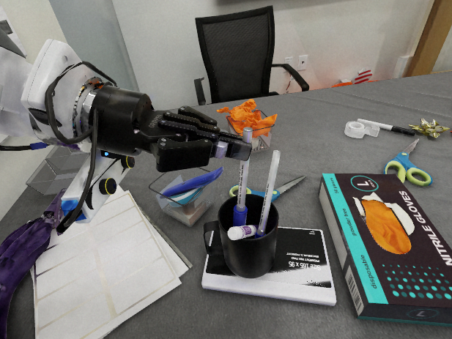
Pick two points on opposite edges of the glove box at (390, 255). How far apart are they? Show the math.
Actual size ≈ 15.9 cm
Edge pixels: (346, 286), (434, 225)
Apparent size = sqrt((434 - 346)^2 + (286 - 225)^2) = 107 px
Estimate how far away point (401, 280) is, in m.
0.307
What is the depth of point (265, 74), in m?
1.513
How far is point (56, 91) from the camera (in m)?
0.209
